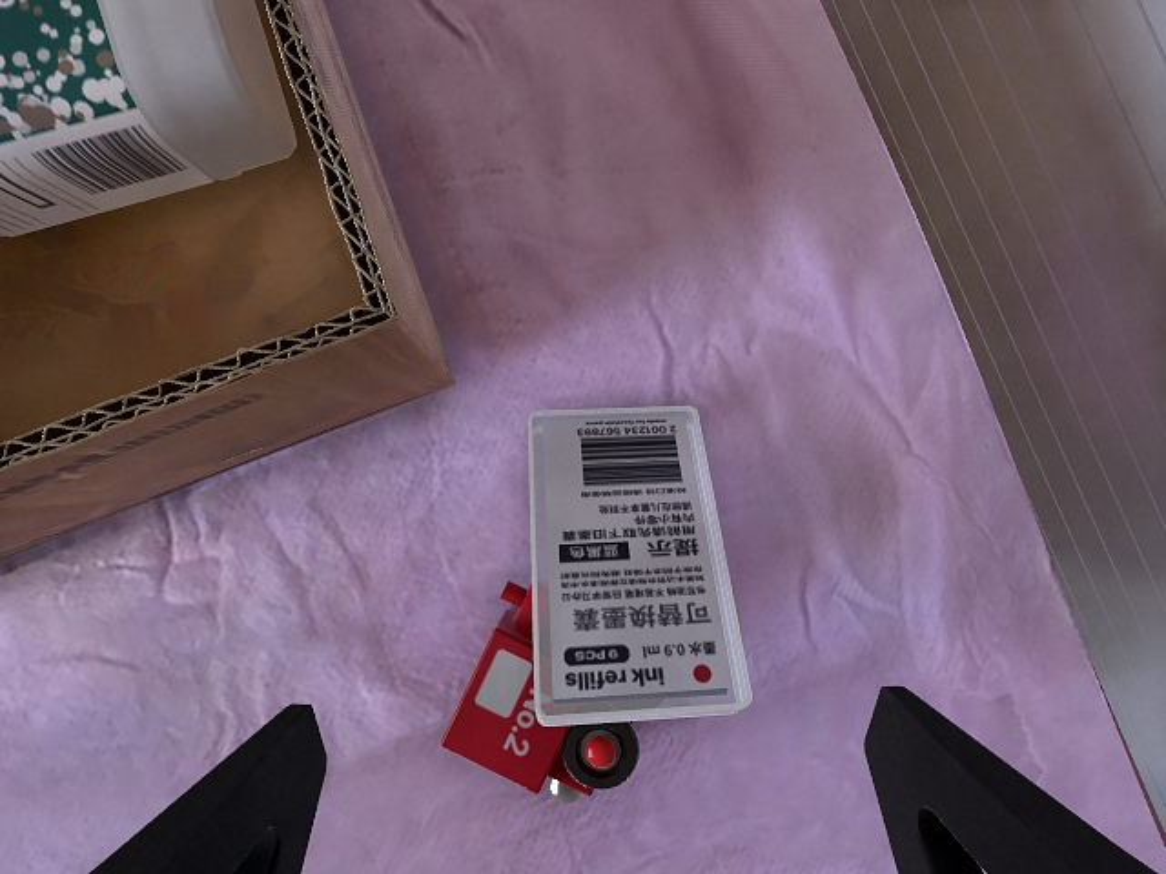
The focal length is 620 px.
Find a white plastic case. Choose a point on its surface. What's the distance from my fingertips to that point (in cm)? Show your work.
Where the fingertips would meet: pixel (594, 721), depth ≈ 9.4 cm
White plastic case: pixel (634, 656), depth ≈ 15.0 cm
Ahead = object depth - fingertip depth = 15.0 - 9.4 = 5.6 cm
Right of the fingertips ≈ 1.1 cm
Down from the fingertips ≈ 1.0 cm
Distance = √(ahead² + right² + down²) = √(5.6² + 1.1² + 1.0²) = 5.8 cm
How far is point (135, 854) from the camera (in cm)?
6.2
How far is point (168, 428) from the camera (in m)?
0.127
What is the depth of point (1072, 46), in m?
0.312
